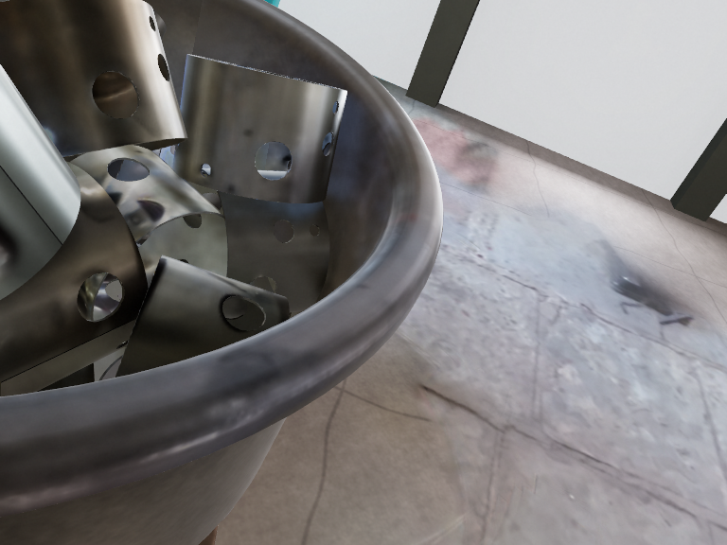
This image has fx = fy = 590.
(1) How far back from the lens is the punched metal cylinder @ [241, 143]? Roughly is fine.
Solution: 35 cm
(2) I'd like to know which is nearer the camera: point [129, 485] or point [401, 147].
Solution: point [129, 485]
(3) Need depth of point [246, 356] from the camera. Roughly is fine.
Solution: 18 cm
(4) I'm wondering how far point [193, 307] is from the punched metal cylinder @ [241, 143]. Roughly is fine.
Solution: 11 cm
(5) Could you estimate how far point [292, 347] is from the camera? Roughly is fine.
Solution: 19 cm
(6) Kindly provide the distance between point [206, 379] and point [214, 99]. Roughly is fine.
Solution: 22 cm
(7) the depth at point [193, 307]? Roughly is fine.
Solution: 29 cm
(8) I need to know: is point [214, 99] over 17 cm from the camera? Yes or no?
Solution: yes
